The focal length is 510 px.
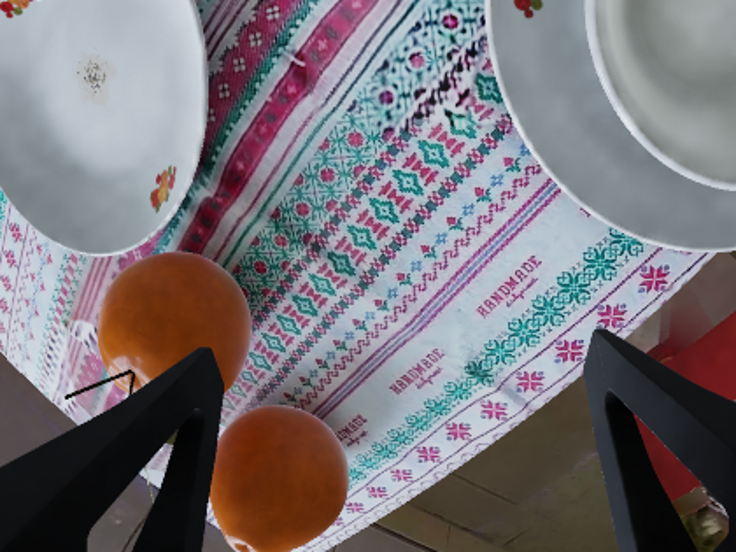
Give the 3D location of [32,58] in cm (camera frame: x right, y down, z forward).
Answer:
(-19.8, -11.8, 23.1)

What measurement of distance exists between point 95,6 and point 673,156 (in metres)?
0.267

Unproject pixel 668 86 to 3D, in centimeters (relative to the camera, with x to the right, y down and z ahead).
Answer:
(11.2, -7.0, 15.8)

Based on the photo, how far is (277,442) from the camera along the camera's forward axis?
0.826 ft

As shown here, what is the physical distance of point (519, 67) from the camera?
0.534 feet

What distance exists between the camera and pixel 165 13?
20.2 cm

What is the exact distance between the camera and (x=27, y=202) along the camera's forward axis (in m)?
0.249

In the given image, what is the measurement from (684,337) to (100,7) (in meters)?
0.794

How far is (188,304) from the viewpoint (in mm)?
214

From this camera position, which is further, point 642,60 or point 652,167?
point 652,167

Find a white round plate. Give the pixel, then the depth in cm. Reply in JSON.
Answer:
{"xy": [70, 106], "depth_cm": 23.7}

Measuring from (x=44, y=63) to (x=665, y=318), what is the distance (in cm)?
85.3

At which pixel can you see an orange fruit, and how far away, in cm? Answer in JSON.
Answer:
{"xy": [283, 467], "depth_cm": 24.3}

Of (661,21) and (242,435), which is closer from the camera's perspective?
(661,21)

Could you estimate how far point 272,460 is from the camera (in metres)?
0.245

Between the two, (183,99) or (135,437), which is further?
(183,99)

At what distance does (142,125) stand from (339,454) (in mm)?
201

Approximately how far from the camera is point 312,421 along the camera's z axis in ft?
0.904

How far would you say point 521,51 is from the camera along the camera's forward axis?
0.162m
